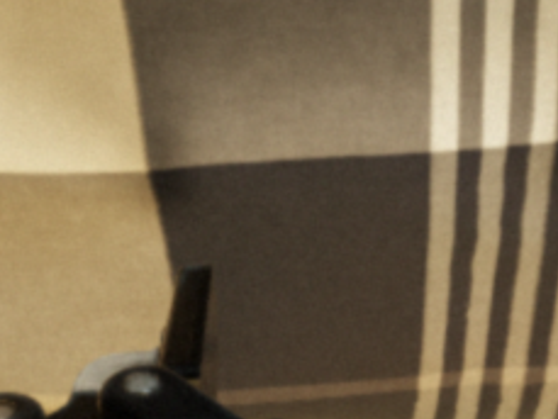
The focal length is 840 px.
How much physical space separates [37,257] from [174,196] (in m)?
0.04

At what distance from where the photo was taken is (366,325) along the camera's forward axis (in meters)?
0.21

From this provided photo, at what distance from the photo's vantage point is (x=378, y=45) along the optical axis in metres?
0.17

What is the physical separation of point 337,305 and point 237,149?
0.172 feet

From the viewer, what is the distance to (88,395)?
120 millimetres

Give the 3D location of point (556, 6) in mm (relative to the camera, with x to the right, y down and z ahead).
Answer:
(56, -41, 174)

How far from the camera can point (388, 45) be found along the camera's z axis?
17.0 centimetres

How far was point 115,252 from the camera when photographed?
197 millimetres

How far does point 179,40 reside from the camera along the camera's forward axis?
16.5 centimetres

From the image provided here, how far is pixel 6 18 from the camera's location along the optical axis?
0.536 feet

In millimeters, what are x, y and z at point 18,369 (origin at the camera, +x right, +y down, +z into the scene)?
(-70, 42, 220)

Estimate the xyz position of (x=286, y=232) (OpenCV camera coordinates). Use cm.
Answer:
(0.1, 0.5, 19.3)

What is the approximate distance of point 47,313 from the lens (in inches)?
8.26

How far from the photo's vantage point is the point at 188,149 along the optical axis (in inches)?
7.01

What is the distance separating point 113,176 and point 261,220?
0.04 metres
